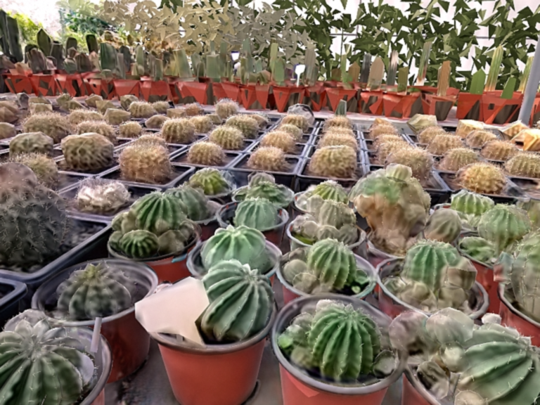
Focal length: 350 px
What depth does the camera see the beige label at (181, 311) at? Tell me briefly.
Answer:
29.1cm.
Are the camera and the spot at pixel (362, 127) less than 60cm apart?
Answer:
no
Which of the spot at pixel (406, 256) and the spot at pixel (517, 221) is the camera farther from? Answer in a sentence.
Answer:
The spot at pixel (517, 221) is more distant.
Can you estimate how far the beige label at (181, 311) is from the spot at pixel (517, 221)? Tell me briefly.
Answer:
Looks like 45.1cm.
Is the spot at pixel (78, 238) more distant from the camera than 30cm?
Answer:
yes
How far off is the spot at pixel (419, 301) from whoever took this picture? Tell me briefly.
Answer:
Maybe 37.0cm.
What's the z-distance of the spot at pixel (178, 110) from the camera? Tell me briefly.
Answer:
Looks like 125.1cm.
